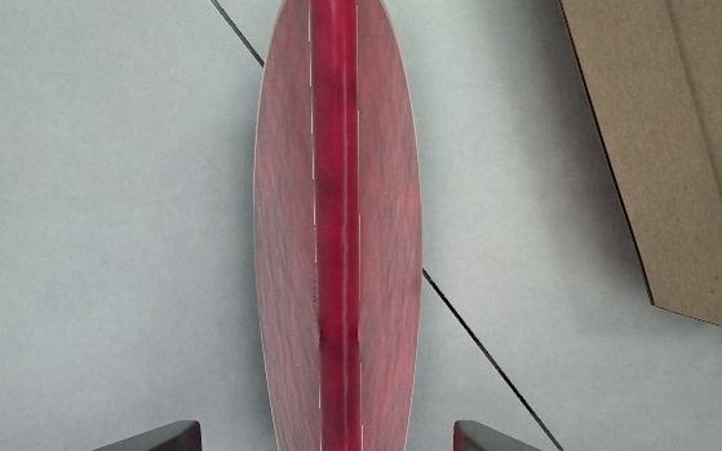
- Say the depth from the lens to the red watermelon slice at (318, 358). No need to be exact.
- approx. 6 in
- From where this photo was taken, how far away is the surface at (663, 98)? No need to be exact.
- approx. 7 in
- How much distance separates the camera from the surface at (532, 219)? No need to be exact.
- approx. 8 in
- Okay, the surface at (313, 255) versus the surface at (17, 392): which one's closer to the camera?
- the surface at (313, 255)
